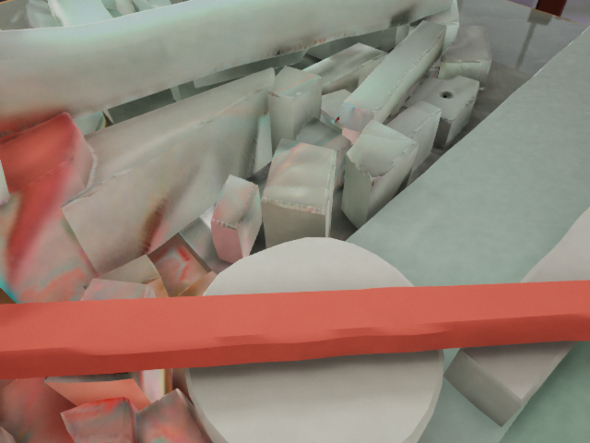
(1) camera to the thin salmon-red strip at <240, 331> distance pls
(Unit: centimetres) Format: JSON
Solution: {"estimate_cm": 10.9}
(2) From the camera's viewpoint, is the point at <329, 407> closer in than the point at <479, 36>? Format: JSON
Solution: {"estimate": true}
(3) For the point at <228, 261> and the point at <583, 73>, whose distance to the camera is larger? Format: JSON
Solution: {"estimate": "point at <583, 73>"}
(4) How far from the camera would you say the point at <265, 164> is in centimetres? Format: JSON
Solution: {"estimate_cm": 23.0}
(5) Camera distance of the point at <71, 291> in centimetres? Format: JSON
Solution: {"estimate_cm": 16.8}
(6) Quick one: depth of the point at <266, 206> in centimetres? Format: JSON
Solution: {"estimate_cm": 16.3}
